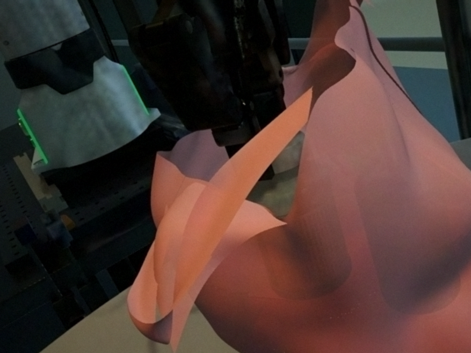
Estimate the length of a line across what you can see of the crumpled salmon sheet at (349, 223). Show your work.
Real size ≈ 14.5 cm
Endpoints: (170, 344), (455, 152)
Size in the image = √((455 − 170)² + (344 − 152)²) = 344 px
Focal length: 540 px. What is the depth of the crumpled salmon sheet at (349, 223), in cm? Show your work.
Depth = focal length × real size ÷ size in the image = 540 × 14.5 ÷ 344 = 22.8 cm
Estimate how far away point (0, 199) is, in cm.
79.1
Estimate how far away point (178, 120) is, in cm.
75.5
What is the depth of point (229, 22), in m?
0.264
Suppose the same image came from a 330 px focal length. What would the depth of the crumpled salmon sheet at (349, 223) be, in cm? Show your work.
Depth = focal length × real size ÷ size in the image = 330 × 14.5 ÷ 344 = 13.9 cm
